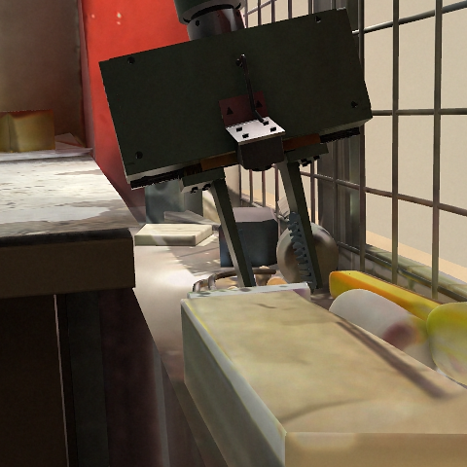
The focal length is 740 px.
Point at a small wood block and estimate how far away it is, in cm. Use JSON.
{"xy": [190, 235], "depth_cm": 70.9}
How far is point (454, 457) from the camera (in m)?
0.196
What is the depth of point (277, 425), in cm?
20.7
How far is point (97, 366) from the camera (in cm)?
139.7
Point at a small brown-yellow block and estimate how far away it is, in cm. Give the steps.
Location: (34, 132)
Edge pixels: (24, 111), (27, 151)
Size in pixels = √((27 - 24)² + (151 - 111)²) = 40 px
Real size ≈ 5.9 cm
Depth = focal length · real size / size in pixels = 740 · 5.9 / 40 = 109.2 cm
